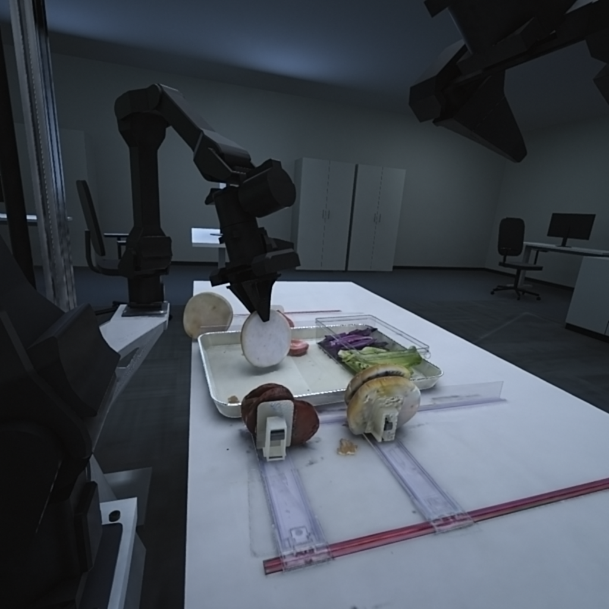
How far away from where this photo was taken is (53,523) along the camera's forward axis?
0.600 ft

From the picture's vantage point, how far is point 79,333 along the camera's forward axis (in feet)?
0.580

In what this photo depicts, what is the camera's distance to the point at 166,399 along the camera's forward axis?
1.826 meters

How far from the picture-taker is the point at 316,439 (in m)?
0.411

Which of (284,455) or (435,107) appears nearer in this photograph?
(435,107)

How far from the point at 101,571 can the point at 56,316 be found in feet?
0.545

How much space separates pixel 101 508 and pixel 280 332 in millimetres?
343

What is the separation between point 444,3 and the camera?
202mm

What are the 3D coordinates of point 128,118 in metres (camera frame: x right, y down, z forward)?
(-0.311, -0.330, 0.614)

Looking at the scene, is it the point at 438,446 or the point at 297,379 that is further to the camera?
the point at 297,379

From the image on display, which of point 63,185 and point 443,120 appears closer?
point 443,120

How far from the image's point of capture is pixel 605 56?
0.535ft

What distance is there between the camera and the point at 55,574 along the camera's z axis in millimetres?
189

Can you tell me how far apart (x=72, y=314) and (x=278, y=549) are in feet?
0.760

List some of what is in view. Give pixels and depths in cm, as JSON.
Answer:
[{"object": "bun", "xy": [272, 346], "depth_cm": 56.2}, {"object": "clear plastic holder", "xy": [305, 549], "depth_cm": 27.4}]

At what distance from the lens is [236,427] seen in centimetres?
42.3

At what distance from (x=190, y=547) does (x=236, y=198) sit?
1.389 ft

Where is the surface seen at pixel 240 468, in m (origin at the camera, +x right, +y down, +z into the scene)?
(-0.066, 0.170, 0.358)
